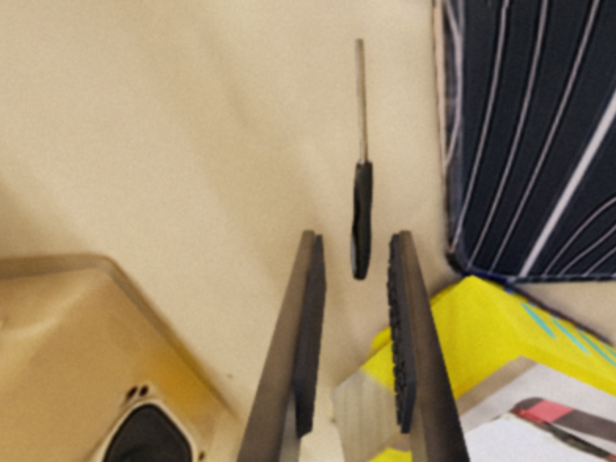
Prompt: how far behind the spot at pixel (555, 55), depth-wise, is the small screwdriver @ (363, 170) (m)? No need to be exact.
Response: 0.03

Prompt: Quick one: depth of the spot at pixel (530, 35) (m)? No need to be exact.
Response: 0.07

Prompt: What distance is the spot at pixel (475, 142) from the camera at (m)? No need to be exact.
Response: 0.09

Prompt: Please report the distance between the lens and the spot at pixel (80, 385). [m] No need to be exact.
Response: 0.16

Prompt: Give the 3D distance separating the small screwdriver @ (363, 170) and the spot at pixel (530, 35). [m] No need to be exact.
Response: 0.05

